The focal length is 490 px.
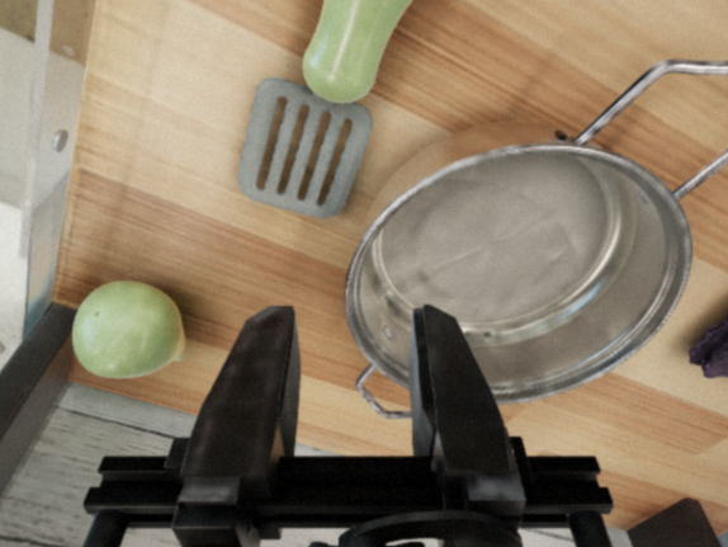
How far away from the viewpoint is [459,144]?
0.131 m

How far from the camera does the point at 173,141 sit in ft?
0.471

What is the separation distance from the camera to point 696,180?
12.3 cm

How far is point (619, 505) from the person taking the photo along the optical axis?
0.931 ft

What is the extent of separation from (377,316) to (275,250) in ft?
0.136

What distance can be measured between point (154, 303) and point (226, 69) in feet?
0.253

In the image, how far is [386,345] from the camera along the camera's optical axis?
0.164 metres

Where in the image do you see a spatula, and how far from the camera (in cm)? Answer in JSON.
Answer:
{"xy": [364, 17], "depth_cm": 10.5}

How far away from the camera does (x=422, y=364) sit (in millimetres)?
110

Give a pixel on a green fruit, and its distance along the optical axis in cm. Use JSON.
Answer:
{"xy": [147, 324], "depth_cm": 15.6}

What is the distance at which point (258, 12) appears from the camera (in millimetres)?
122

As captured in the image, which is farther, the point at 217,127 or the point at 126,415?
the point at 126,415

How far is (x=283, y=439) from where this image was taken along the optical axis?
10.4 cm

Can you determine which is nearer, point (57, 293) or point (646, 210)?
point (646, 210)

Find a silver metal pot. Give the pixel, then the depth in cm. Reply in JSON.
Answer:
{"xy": [608, 269], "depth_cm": 16.9}

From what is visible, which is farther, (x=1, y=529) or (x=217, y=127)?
(x=1, y=529)

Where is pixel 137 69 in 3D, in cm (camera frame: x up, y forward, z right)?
(5.4, 13.1, -6.0)

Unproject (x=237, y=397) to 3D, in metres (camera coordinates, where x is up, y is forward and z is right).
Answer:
(-0.025, 0.101, -0.026)

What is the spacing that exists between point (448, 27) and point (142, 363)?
134 mm

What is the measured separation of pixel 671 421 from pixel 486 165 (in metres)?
0.171
